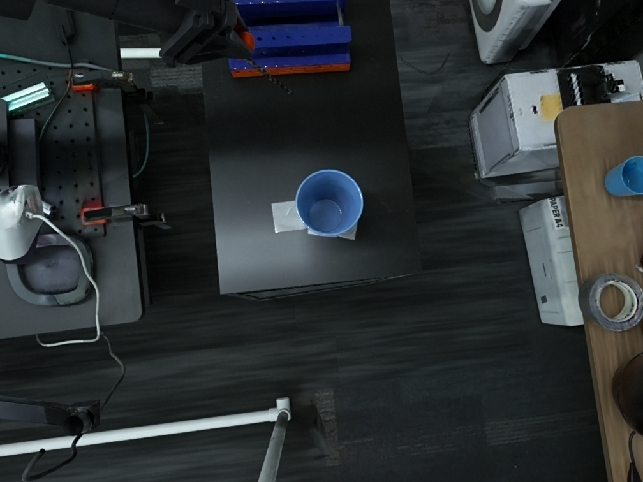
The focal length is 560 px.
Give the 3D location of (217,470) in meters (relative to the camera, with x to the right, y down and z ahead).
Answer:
(-0.323, 0.719, 1.785)

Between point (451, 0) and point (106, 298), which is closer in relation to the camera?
point (106, 298)

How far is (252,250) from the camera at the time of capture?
88.6 centimetres

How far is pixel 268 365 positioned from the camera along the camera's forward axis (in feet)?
5.974

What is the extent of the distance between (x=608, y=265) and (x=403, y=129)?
1.877 ft

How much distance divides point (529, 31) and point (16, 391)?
192.9 cm

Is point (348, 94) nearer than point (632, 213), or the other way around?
point (348, 94)

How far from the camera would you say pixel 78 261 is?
0.938m

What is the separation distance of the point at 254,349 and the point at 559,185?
1158 millimetres

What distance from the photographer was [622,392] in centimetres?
111.8

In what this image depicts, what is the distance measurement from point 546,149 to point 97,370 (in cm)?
150.9

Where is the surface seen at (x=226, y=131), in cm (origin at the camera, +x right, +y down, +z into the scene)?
(-15.2, -17.5, 90.4)

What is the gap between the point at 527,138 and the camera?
152.4 centimetres

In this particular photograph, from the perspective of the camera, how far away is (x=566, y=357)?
6.064ft

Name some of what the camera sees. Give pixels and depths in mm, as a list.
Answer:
- air purifier (500, 1): 1648 mm

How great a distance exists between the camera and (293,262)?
2.907 ft

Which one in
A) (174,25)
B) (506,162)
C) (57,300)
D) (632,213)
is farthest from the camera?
(506,162)

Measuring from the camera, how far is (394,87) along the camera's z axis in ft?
3.016
